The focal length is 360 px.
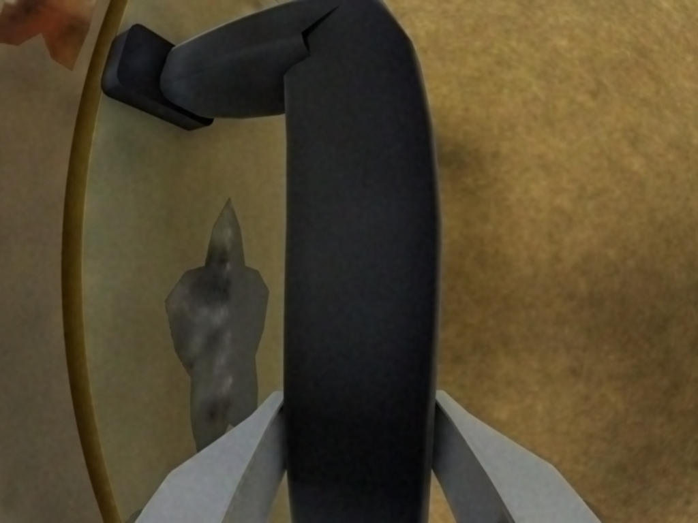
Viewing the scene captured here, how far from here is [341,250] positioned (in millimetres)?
71

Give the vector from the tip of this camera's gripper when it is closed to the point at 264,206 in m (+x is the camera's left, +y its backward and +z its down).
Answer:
(0.042, -0.077, -0.068)

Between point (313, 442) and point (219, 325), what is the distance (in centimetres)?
7.8

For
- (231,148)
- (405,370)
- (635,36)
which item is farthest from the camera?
(635,36)

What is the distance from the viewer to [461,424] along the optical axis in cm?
6.6

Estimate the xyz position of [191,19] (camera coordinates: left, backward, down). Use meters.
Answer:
(0.060, -0.108, -0.092)

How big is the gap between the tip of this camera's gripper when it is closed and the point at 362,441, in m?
0.022

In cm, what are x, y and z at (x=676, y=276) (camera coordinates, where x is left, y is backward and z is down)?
(-20.8, -16.4, 1.0)

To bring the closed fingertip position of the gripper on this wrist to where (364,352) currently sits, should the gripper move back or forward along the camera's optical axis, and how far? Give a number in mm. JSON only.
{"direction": "back", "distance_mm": 19}

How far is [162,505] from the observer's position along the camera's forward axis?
3.7cm

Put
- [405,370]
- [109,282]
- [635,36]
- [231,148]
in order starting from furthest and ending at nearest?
[635,36]
[231,148]
[109,282]
[405,370]

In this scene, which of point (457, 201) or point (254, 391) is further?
point (457, 201)

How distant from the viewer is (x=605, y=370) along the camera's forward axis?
18.3 centimetres

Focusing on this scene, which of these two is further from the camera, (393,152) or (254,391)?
(254,391)

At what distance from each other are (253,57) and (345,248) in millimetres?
51

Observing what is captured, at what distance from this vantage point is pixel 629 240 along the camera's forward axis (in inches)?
6.98

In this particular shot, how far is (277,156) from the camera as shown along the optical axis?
0.174 metres

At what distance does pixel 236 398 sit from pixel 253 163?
103 millimetres

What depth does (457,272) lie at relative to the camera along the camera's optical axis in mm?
218

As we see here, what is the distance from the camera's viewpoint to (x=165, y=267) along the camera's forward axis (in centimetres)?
10.9

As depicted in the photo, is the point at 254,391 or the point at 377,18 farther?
the point at 254,391

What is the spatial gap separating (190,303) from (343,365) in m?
0.075

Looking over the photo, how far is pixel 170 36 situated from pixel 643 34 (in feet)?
0.956

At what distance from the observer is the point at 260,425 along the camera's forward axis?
0.066 m

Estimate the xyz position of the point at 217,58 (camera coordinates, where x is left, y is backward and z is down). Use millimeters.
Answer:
(32, -76, -50)

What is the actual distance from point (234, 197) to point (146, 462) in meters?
0.107

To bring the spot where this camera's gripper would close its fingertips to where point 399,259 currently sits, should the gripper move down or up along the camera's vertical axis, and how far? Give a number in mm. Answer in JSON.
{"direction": "up", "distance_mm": 43}
